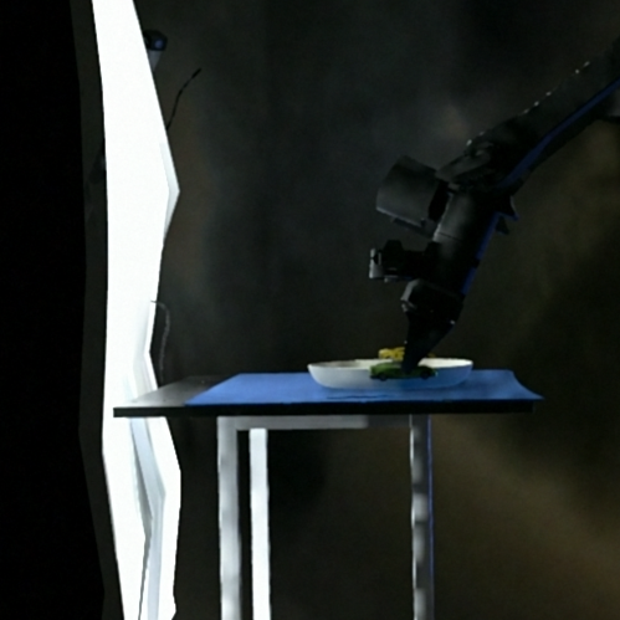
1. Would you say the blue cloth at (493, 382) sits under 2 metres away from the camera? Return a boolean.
True
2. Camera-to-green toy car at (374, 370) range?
Looks like 1.5 metres.
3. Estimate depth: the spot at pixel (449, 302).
About 1.5 metres from the camera.
